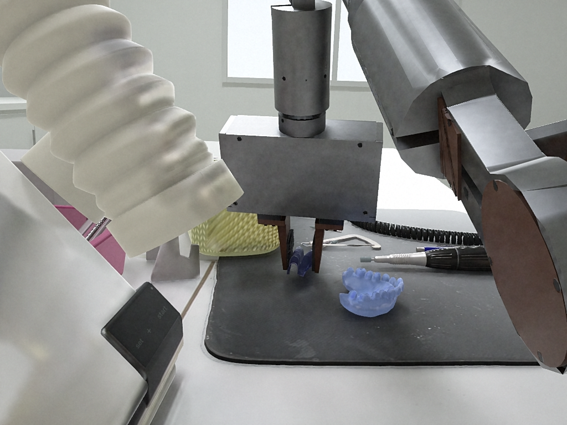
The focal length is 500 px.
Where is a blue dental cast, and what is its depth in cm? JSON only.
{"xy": [379, 298], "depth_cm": 44.4}
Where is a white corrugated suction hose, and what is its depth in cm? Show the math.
Position in the image: (69, 54)
Edges: (49, 146), (155, 75)
Size in the image = sqrt((155 - 49)^2 + (146 - 75)^2) = 128 px
Actual size: about 5.4 cm
Depth = focal length * actual size / size in the image = 500 * 5.4 / 128 = 21.1 cm
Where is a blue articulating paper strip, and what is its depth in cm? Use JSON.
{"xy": [299, 258], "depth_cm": 52.3}
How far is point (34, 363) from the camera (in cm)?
22.1
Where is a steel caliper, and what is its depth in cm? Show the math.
Position in the image: (350, 236)
Edges: (325, 239), (374, 241)
Size in the image = sqrt((374 - 325)^2 + (241 - 239)^2) = 49 px
Actual size: about 6.7 cm
Depth = focal length * actual size / size in the image = 500 * 6.7 / 49 = 68.4 cm
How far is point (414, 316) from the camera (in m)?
0.448
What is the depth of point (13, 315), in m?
0.229
